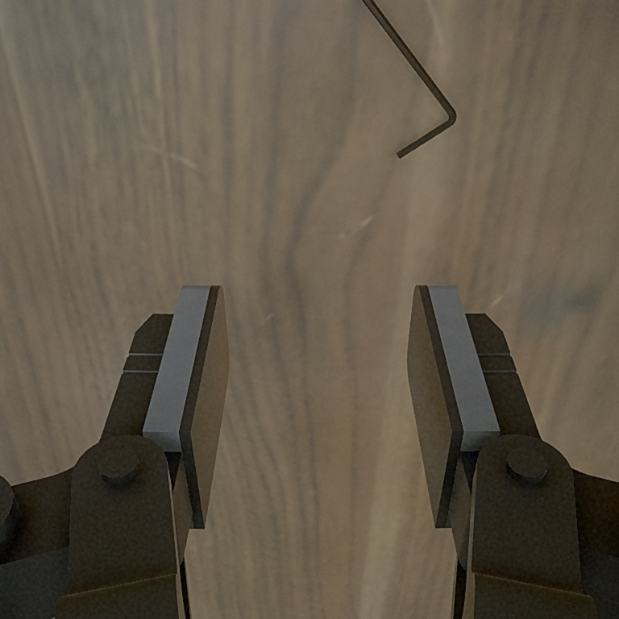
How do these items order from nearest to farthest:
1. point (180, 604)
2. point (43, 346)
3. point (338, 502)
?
point (180, 604), point (43, 346), point (338, 502)

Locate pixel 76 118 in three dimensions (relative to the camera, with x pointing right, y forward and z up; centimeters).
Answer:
(-6.2, 19.4, 5.1)

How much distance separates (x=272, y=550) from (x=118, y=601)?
0.267 metres

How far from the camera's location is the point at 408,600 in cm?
35.5

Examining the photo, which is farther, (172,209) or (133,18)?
(172,209)

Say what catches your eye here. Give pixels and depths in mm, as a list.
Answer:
- thin hex key [433, 88]: 184 mm

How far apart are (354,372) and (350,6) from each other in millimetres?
124

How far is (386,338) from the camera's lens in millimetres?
243

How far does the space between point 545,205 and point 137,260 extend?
0.403 ft

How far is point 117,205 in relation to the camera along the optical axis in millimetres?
211

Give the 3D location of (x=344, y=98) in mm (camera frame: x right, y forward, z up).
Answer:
(9, 189, 55)

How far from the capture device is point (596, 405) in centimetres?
26.2

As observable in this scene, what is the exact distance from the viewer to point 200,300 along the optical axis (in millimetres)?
123

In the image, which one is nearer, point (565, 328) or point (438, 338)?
point (438, 338)

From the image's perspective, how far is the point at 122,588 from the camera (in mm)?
75

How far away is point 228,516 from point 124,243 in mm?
144

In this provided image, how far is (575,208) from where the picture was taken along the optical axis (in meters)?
0.209

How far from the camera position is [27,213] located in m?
0.214
